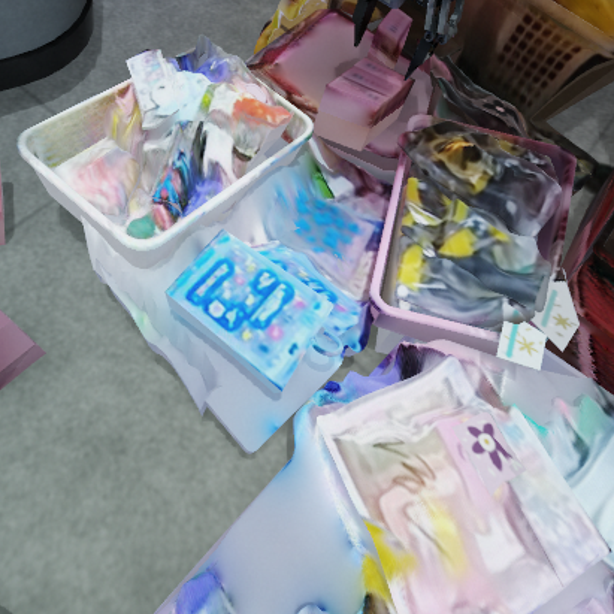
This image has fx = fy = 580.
Point (295, 314) appears at a camera distance of 52.9 cm.
Point (435, 111) appears at a camera distance of 74.7 cm.
Point (501, 17) appears at a camera distance of 75.2 cm.
Point (538, 168) appears at a camera distance of 65.2 cm.
Point (232, 546) appears at a camera distance of 51.7 cm.
Point (327, 375) appears at a camera distance of 58.5 cm.
Between point (538, 168) and point (295, 314), the distance is 33.6 cm.
